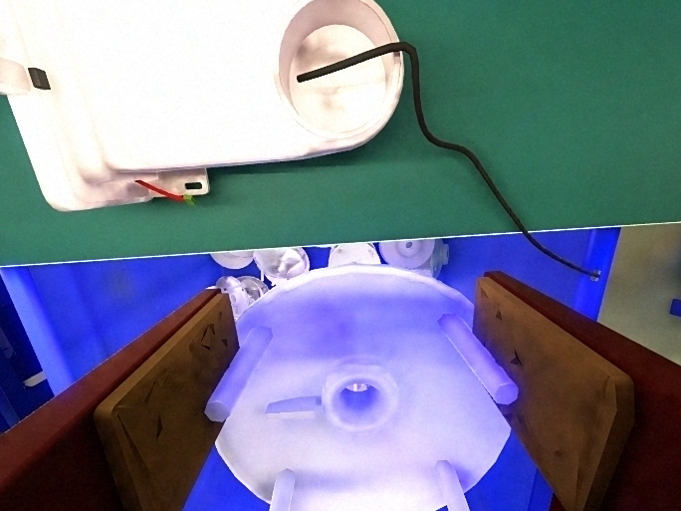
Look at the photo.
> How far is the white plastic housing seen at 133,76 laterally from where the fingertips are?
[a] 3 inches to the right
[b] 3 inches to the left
b
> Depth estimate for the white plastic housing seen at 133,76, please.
5 inches
